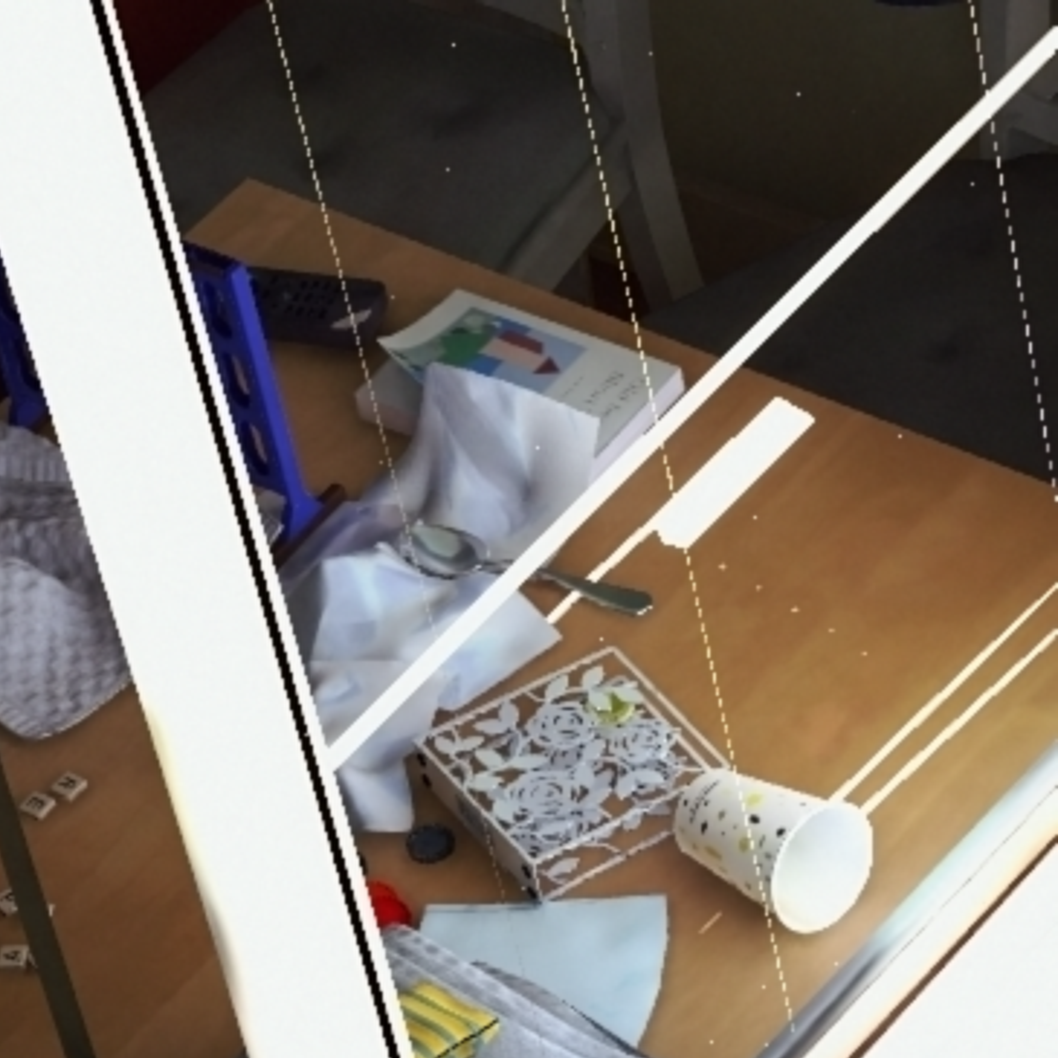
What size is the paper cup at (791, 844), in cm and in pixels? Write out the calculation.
Actual size: about 12.5 cm
Endpoints: (699, 776), (857, 893)
Apparent size = sqrt((857 - 699)^2 + (893 - 776)^2) = 197 px
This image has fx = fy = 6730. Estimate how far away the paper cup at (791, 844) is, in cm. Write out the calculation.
Distance from the camera = focal length * actual size / apparent size = 6730 * 12.5 / 197 = 427.0 cm
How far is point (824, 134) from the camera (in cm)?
566.8
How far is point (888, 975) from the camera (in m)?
4.23
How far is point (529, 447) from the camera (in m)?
4.58
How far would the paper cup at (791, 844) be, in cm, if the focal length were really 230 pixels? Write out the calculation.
Distance from the camera = focal length * actual size / apparent size = 230 * 12.5 / 197 = 14.6 cm
